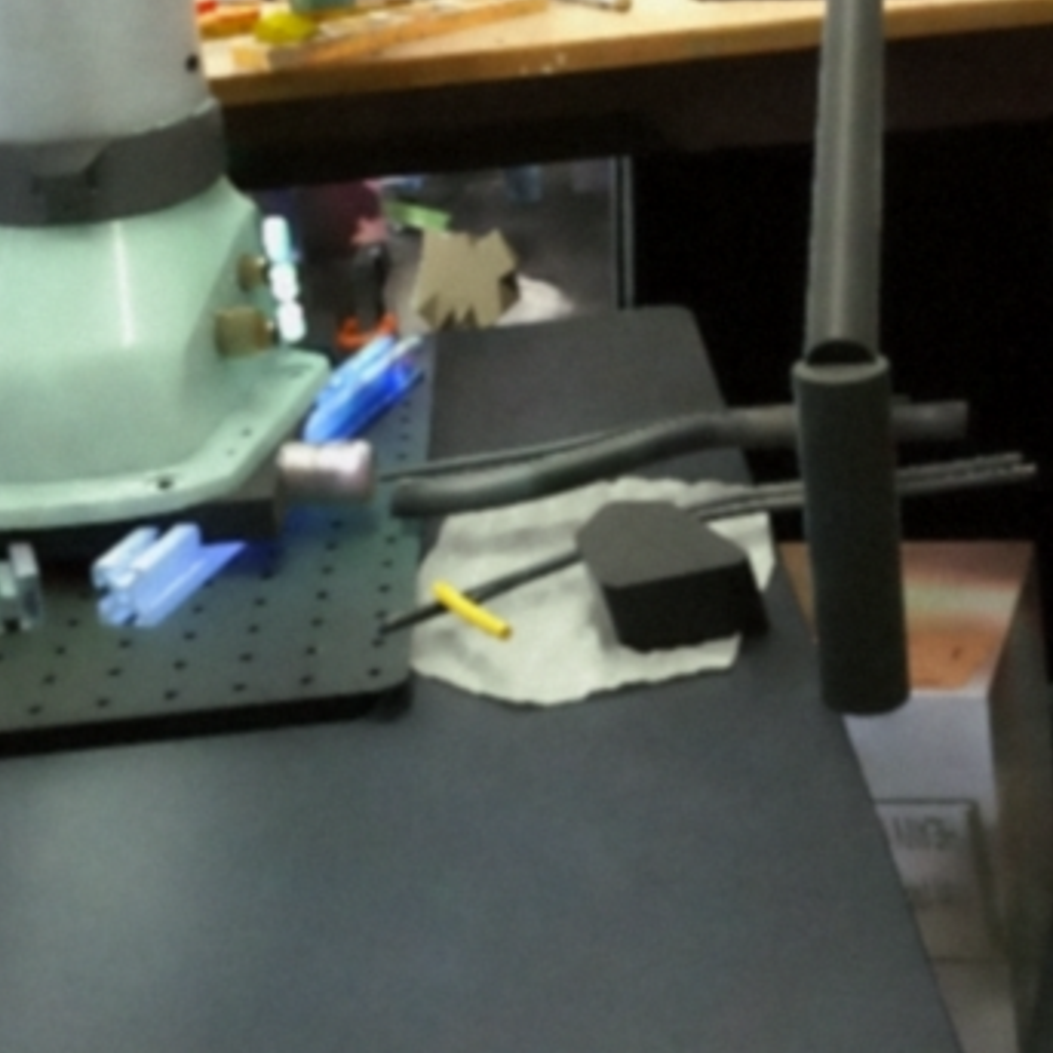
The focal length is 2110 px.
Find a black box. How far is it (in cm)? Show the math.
Pixel: (695, 569)
Opposite edges: (594, 598), (742, 549)
Size in the image = √((742 − 594)² + (598 − 549)²) = 156 px
True size ≈ 5.9 cm
Distance = focal length × true size ÷ size in the image = 2110 × 5.9 ÷ 156 = 79.8 cm
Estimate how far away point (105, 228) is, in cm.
91.4
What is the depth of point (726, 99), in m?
1.355
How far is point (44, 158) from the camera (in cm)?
91.2
